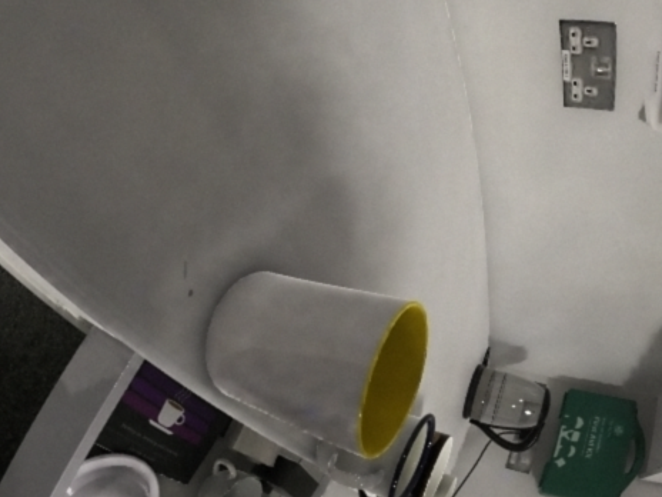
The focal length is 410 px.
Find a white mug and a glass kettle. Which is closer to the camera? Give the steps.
White mug: at (343, 396), depth: about 16.1 cm
Glass kettle: at (521, 407), depth: about 90.8 cm
Comparison: 16.1 < 90.8
Answer: white mug
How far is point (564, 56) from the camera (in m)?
0.441
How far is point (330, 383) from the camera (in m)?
0.165
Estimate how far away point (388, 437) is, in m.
0.201
